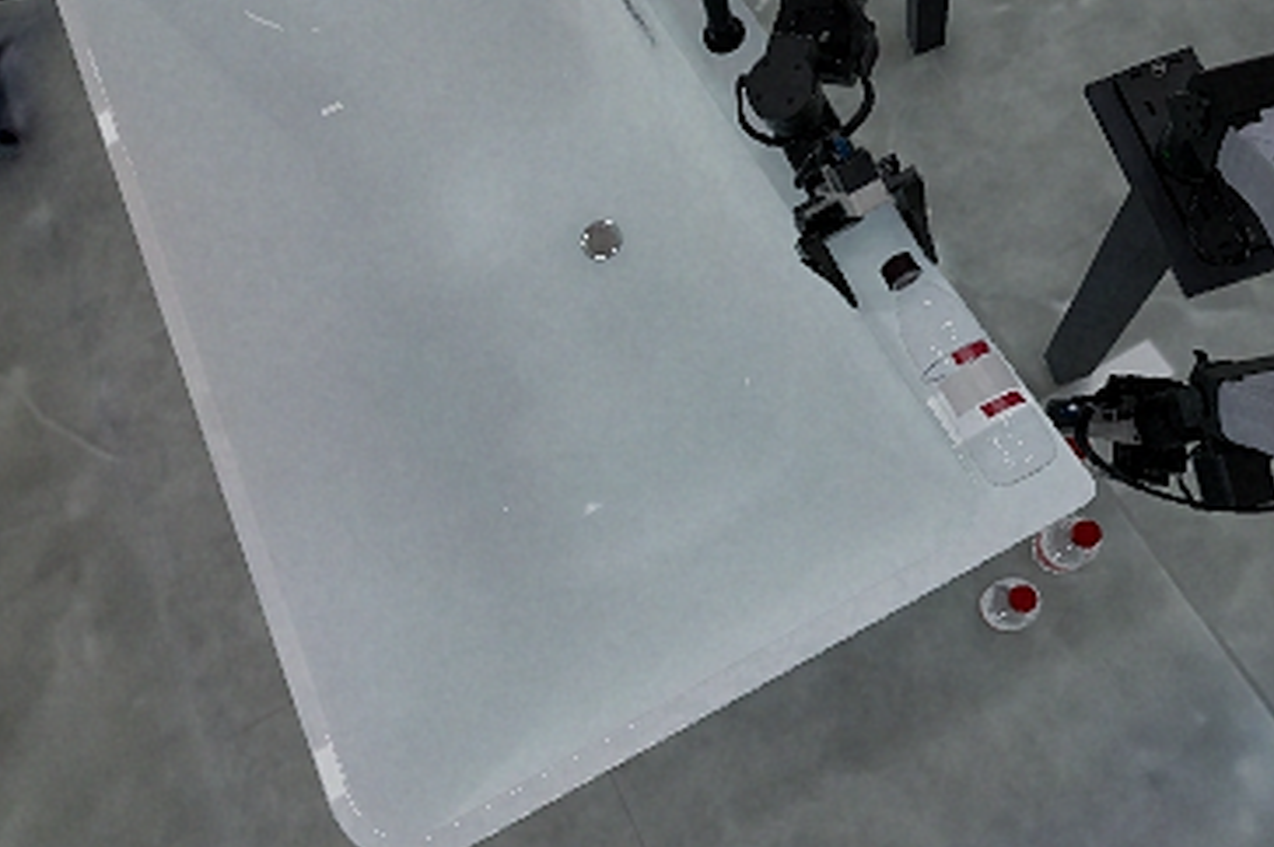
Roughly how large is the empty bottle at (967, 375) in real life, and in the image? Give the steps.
Actual span ≈ 22.2 cm
Edge pixels: (894, 256), (1029, 475)
Span in pixels = sqrt((1029 - 894)^2 + (475 - 256)^2) = 257 px
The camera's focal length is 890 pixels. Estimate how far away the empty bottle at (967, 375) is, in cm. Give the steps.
Distance from the camera = focal length * actual span / span in pixels = 890 * 22.2 / 257 = 76.9 cm
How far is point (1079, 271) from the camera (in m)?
1.355
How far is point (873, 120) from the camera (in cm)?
150.3
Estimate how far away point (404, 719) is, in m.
0.965
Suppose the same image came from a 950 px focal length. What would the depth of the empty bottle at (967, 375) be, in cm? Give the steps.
Distance from the camera = focal length * actual span / span in pixels = 950 * 22.2 / 257 = 82.1 cm
